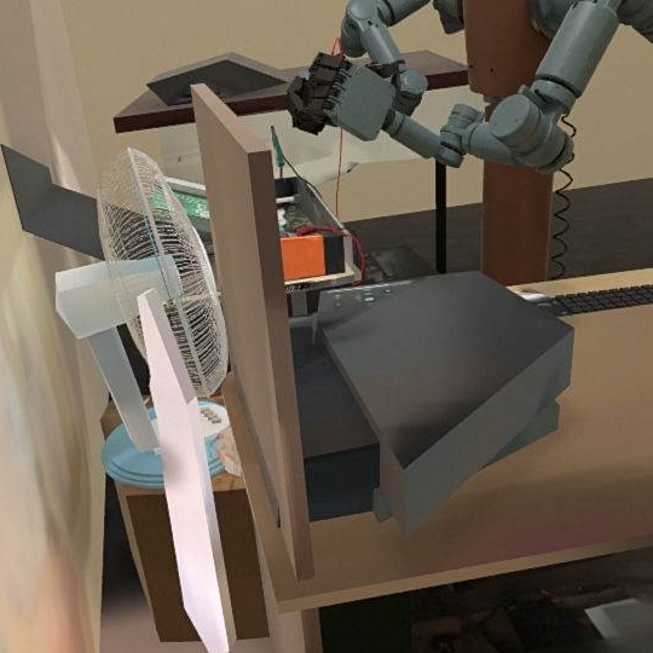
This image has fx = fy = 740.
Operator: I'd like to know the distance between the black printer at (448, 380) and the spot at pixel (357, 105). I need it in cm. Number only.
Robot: 71
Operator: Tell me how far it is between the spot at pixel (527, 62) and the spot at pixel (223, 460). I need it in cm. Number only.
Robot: 98
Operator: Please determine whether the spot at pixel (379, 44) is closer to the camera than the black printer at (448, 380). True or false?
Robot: false
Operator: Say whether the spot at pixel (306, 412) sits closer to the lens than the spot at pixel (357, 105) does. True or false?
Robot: true
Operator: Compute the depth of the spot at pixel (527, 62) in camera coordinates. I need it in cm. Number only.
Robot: 149
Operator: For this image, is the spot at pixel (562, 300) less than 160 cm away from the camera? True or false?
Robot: true
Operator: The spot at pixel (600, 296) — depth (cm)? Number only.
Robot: 124
